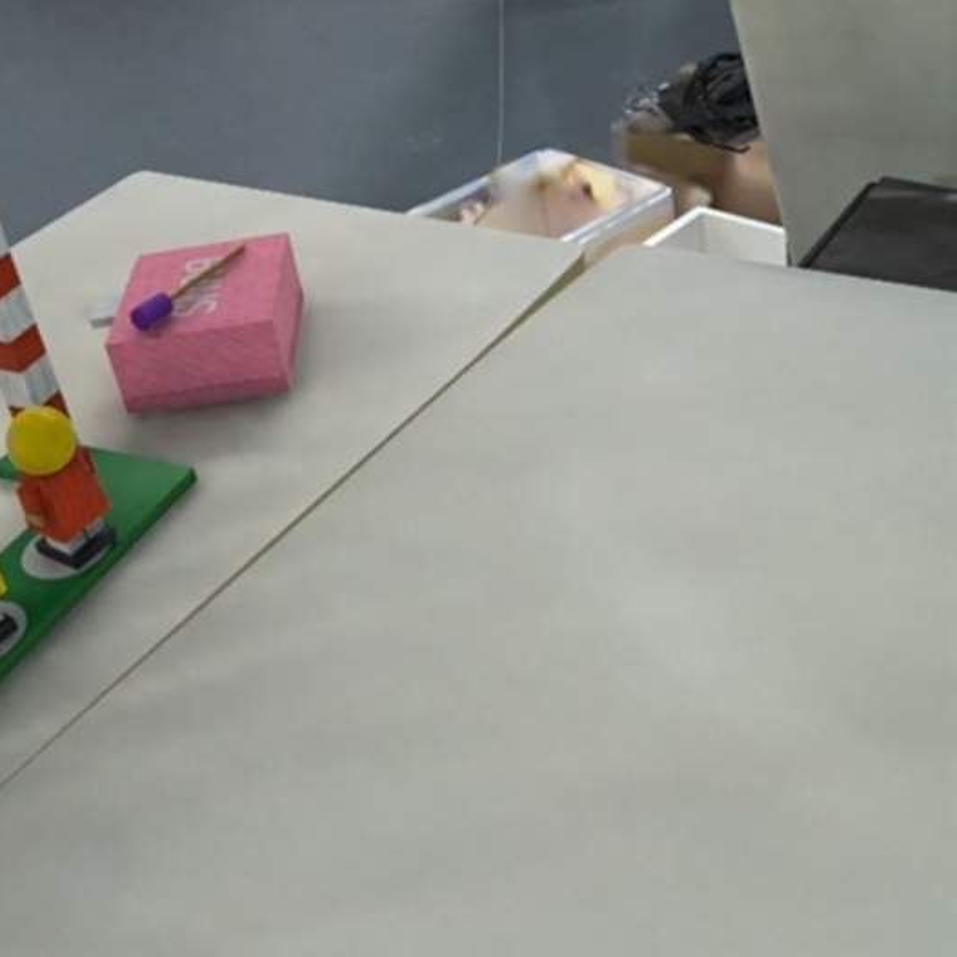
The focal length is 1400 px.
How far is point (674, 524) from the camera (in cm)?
60.7
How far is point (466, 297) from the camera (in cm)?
81.0
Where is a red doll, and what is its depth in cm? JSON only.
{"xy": [71, 513], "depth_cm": 63.6}
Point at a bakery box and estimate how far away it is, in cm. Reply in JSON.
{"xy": [250, 304], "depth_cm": 75.5}
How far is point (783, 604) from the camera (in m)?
0.554
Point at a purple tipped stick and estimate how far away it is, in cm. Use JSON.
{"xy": [148, 313], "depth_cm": 74.3}
